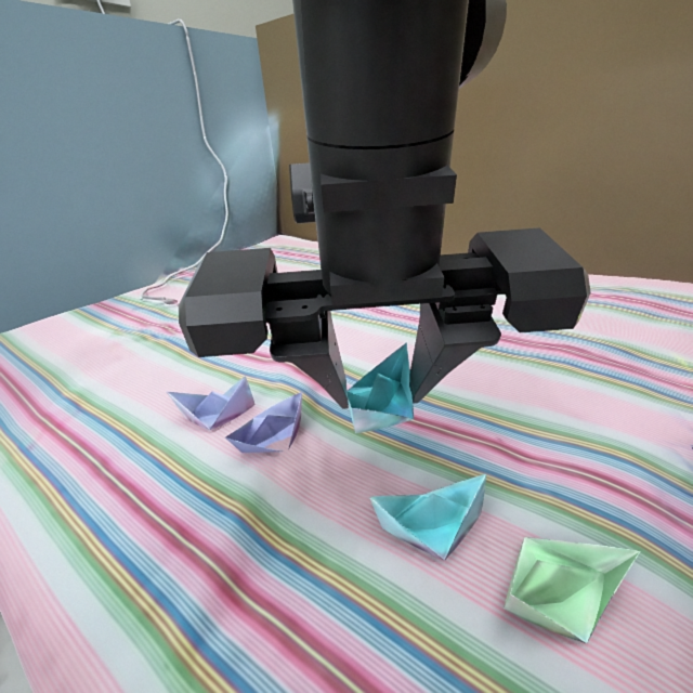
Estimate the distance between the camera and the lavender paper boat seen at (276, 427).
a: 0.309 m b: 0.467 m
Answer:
a
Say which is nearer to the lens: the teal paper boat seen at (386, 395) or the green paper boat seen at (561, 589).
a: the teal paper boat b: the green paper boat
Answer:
b
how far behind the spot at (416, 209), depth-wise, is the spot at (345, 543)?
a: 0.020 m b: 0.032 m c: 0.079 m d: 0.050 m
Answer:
c
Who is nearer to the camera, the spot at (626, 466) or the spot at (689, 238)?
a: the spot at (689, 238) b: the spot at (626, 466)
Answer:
b
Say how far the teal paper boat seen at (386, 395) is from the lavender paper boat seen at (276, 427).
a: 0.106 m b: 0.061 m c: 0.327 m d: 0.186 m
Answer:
a
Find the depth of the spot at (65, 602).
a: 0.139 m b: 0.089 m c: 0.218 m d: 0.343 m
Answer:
c
